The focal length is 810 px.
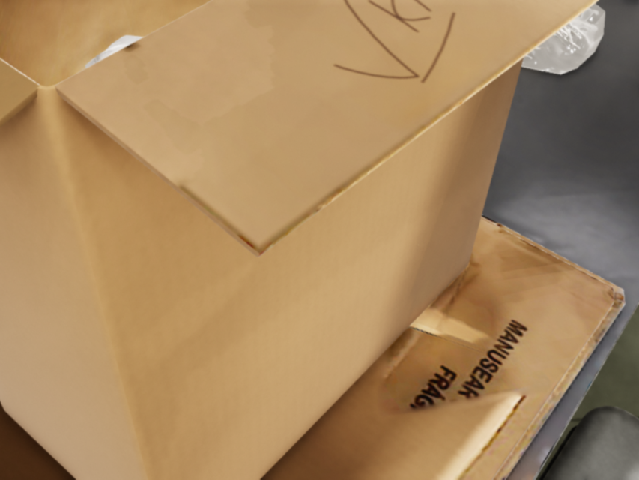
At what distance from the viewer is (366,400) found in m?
0.52

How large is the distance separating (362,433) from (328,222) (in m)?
0.18

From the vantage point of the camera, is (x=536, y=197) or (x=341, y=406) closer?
(x=341, y=406)

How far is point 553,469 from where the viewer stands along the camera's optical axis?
3.182ft

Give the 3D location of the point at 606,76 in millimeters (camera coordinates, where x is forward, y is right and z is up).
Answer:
(790, 280, 159)

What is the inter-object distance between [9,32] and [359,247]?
19.6 centimetres

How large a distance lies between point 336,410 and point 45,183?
0.32m

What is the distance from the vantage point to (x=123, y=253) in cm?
26.2

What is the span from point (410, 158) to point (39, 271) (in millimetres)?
198

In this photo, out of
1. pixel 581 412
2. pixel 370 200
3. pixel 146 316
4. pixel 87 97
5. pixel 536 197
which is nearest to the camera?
pixel 87 97

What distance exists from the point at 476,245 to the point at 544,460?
0.17 meters

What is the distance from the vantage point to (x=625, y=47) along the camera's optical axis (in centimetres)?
82.5

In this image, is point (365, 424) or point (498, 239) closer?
point (365, 424)

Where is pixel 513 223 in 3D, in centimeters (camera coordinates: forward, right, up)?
(65.2, 15.6, 1.4)

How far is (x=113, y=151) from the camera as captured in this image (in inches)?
9.20

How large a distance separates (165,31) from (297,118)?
1.87 inches

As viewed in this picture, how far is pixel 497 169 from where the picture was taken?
2.276 ft

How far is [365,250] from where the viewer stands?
426 mm

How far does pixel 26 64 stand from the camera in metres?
0.39

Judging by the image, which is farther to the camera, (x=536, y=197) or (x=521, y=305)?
(x=536, y=197)

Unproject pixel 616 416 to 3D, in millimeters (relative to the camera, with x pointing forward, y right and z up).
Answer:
(1000, 367, -218)

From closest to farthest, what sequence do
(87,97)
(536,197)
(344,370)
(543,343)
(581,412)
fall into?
(87,97), (344,370), (543,343), (536,197), (581,412)

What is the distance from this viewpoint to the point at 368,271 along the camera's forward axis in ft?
1.46
